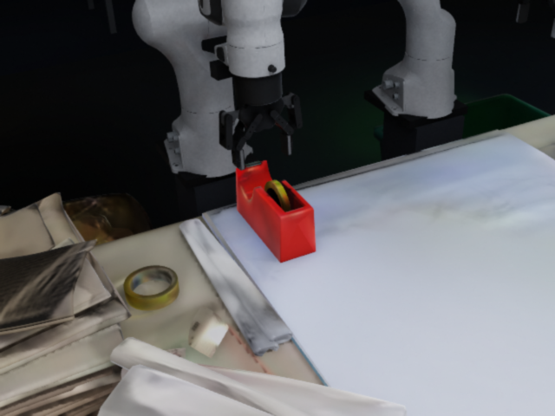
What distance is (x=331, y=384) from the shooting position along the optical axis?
101.3cm

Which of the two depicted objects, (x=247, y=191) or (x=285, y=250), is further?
(x=247, y=191)

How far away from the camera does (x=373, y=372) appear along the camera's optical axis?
1030 mm

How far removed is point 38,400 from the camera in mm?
896

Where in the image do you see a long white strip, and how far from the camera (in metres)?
[223,273], 1.224 metres

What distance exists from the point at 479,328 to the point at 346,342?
20.6 cm

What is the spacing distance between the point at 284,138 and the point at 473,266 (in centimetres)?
39.1

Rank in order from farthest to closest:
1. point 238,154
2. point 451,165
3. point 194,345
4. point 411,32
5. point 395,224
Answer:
point 411,32 > point 451,165 > point 395,224 > point 238,154 > point 194,345

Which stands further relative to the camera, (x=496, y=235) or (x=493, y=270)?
(x=496, y=235)

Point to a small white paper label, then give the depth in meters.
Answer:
(205, 330), 1.110 meters

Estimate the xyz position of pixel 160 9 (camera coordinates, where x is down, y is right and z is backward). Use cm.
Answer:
(-36.4, -21.3, -131.2)

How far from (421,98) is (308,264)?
0.639 m

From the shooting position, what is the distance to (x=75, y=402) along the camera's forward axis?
0.924 m

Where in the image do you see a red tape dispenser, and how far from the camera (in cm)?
(280, 225), 121.5 cm

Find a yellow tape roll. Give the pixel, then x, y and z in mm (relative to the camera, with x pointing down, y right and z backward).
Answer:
[147,270], at (108, -222, -1230)

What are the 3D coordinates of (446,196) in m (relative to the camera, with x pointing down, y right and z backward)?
(-0.023, 0.334, -1.420)

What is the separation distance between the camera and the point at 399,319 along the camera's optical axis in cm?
112.2

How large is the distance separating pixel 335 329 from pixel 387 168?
515 mm

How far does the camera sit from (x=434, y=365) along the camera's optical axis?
1.037 m

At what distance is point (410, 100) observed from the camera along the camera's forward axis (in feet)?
5.584

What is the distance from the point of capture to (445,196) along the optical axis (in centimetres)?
142.0
